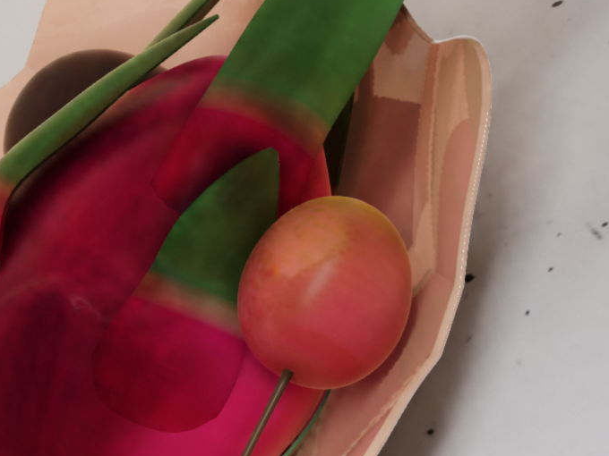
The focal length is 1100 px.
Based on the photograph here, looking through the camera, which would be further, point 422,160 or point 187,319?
point 422,160

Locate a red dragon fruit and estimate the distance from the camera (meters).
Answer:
(41,367), 0.229 meters

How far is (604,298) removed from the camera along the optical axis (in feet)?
0.858

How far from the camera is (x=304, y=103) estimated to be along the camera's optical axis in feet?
0.812

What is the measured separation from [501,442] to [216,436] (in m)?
0.066

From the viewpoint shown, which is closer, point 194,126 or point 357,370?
point 357,370

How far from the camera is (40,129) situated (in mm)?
249

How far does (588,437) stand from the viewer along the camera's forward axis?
242 millimetres

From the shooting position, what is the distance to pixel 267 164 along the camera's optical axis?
9.12 inches

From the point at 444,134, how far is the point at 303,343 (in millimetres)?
59

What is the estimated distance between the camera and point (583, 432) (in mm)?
244

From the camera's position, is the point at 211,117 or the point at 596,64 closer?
the point at 211,117

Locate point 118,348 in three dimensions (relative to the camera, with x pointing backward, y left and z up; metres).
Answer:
(-0.225, 0.038, -0.025)

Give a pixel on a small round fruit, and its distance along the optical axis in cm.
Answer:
[357,308], 21.0 cm

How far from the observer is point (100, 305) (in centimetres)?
22.7

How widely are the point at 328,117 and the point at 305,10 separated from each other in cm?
2.5

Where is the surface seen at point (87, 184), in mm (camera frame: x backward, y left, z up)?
(-240, 48, 10)

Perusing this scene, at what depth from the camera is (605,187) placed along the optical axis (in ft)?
0.920

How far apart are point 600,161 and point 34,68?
7.43 inches
